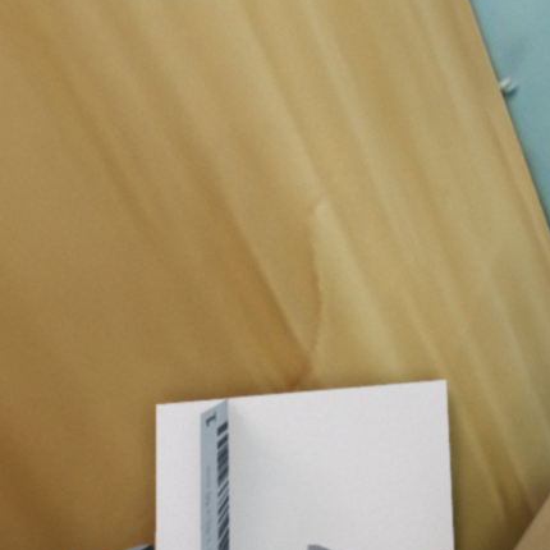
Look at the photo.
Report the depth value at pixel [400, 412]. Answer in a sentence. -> The estimated depth of pixel [400, 412] from the camera is 14.3 centimeters.
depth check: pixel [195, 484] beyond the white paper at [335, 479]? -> No.
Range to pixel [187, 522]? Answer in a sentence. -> Pixel [187, 522] has a depth from the camera of 9.2 centimeters.
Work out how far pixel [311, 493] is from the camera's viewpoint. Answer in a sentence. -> The image puts pixel [311, 493] at a depth of 11.4 centimeters.
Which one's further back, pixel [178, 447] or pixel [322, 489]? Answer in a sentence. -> Of the two, pixel [178, 447] and pixel [322, 489], the farther is pixel [322, 489].
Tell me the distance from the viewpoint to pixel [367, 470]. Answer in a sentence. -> Measured from the camera, pixel [367, 470] is 12.8 centimeters away.
